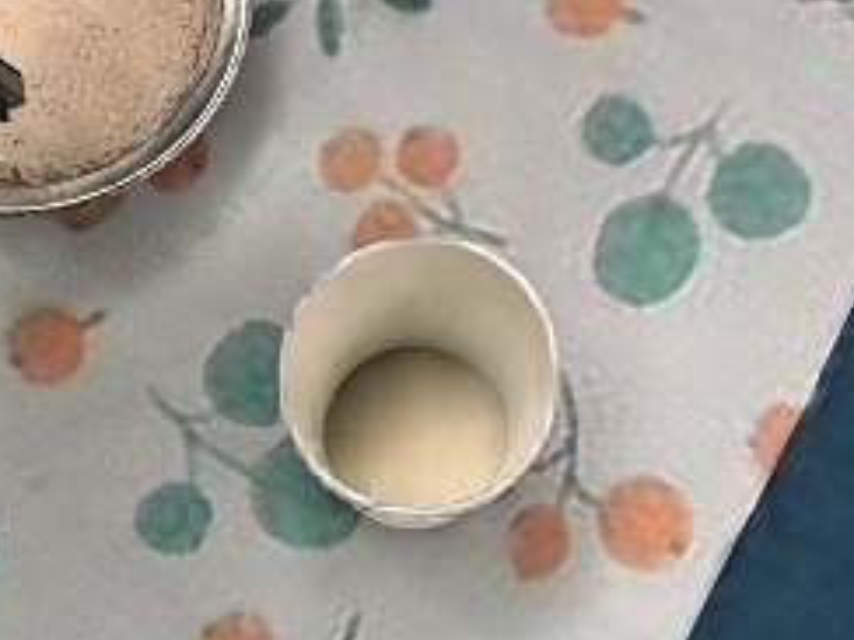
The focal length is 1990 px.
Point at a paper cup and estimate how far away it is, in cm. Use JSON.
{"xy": [418, 330], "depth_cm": 56.8}
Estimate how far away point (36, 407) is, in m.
0.58
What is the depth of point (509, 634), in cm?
57.6
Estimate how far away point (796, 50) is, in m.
0.61
